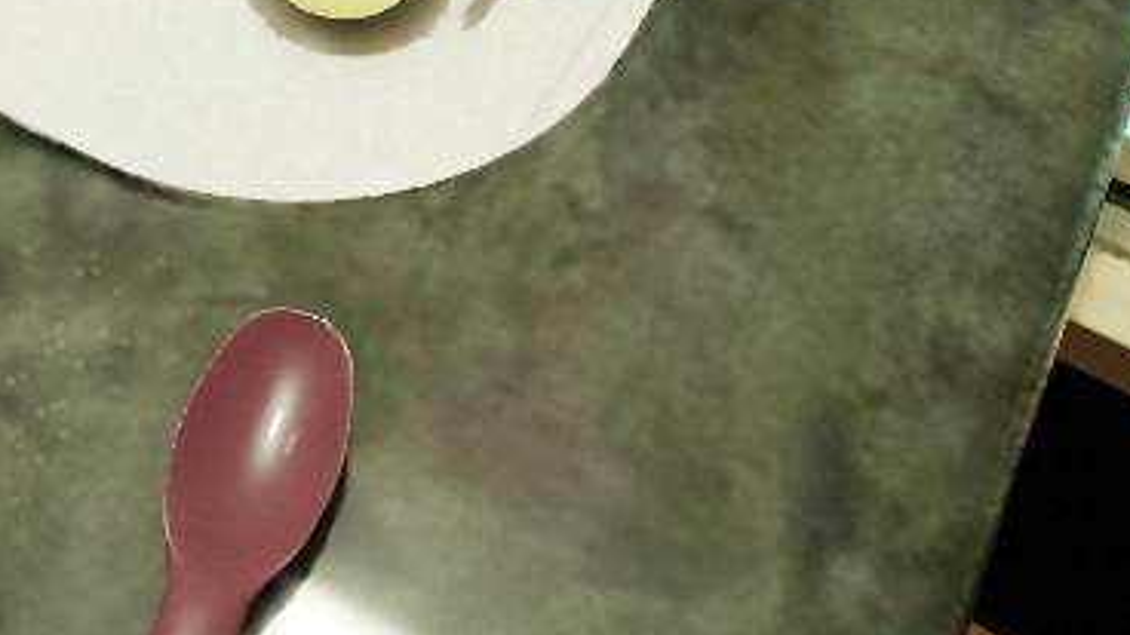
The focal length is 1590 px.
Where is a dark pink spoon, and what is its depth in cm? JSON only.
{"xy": [225, 477], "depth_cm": 24.3}
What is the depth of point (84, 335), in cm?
26.1
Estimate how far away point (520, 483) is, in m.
0.25
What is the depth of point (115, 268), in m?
0.27
